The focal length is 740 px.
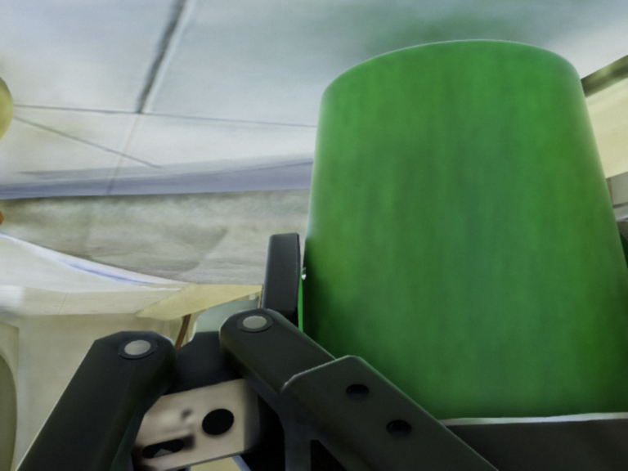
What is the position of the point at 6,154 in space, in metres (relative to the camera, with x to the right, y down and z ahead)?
(-0.101, -0.027, 0.244)

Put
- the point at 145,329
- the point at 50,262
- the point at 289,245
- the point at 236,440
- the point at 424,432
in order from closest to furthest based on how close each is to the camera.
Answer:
the point at 424,432
the point at 236,440
the point at 289,245
the point at 50,262
the point at 145,329

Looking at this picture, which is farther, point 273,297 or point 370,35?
point 370,35

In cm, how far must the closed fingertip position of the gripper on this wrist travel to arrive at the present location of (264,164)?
11.1

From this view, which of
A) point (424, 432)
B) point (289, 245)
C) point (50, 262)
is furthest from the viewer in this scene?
point (50, 262)

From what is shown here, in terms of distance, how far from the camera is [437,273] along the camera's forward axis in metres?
0.128

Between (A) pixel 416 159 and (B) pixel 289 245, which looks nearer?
(A) pixel 416 159

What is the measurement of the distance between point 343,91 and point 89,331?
1.011 m

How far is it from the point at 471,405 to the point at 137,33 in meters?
0.101

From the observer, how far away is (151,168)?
27.0 centimetres

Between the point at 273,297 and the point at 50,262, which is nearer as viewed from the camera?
the point at 273,297

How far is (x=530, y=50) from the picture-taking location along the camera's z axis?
14.2cm

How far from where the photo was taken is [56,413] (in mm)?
101

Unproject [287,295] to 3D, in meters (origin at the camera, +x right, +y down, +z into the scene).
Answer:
(-0.005, 0.011, 0.136)

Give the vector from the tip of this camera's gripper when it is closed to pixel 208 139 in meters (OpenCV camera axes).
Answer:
(-0.064, -0.035, 0.061)

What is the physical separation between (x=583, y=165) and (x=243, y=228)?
0.152 meters

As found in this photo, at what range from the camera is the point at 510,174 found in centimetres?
13.2

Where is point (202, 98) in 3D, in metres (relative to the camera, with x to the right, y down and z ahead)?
(-0.030, -0.037, 0.199)

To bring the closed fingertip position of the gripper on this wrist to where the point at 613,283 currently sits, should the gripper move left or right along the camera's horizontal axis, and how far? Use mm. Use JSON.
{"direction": "right", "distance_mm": 24}

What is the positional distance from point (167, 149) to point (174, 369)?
13.9cm

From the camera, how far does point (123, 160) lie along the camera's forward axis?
25.7 cm

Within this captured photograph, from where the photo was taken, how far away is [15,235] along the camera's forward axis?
0.295 m

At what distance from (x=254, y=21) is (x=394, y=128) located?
4.0 centimetres

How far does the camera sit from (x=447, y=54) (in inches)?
5.51

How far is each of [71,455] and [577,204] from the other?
0.095 m

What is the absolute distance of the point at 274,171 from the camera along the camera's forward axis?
0.921ft

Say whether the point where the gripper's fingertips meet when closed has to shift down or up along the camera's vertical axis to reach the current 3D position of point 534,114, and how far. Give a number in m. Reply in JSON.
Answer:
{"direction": "up", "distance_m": 0.027}
